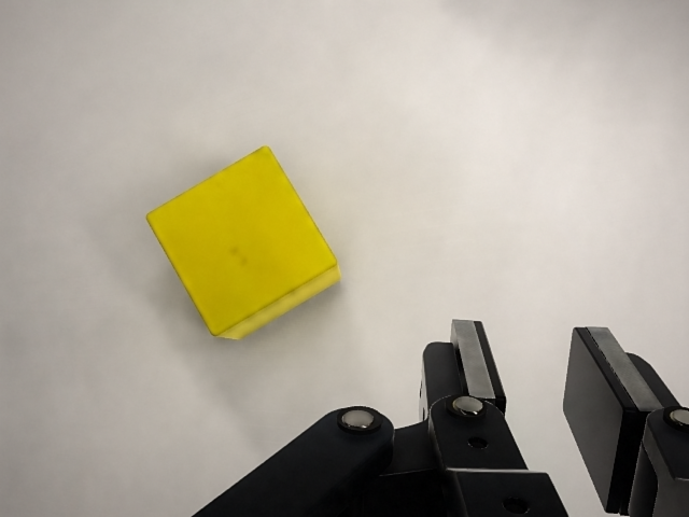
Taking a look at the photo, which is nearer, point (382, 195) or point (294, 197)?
point (294, 197)

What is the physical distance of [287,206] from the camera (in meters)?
0.249

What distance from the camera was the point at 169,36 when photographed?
311mm

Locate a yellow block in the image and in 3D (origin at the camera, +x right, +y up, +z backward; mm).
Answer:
(220,251), at (-42, 2, -247)

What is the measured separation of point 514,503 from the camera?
91 millimetres

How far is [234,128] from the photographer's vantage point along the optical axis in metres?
0.305

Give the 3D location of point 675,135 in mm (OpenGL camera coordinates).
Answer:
(136, 51, -300)

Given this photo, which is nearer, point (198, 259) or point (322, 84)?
point (198, 259)

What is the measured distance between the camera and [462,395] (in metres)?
0.122

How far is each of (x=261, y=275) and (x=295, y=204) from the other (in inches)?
1.06

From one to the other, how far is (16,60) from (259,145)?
11.2cm

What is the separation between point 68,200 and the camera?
0.993 feet

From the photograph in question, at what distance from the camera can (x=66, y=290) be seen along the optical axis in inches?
11.72

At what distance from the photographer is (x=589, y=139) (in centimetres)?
30.1

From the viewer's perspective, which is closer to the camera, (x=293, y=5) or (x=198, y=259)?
(x=198, y=259)

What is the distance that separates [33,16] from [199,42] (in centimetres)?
7.3

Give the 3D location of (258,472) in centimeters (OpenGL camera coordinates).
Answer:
(-1.2, -3.0, -10.3)

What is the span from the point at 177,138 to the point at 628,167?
0.187m
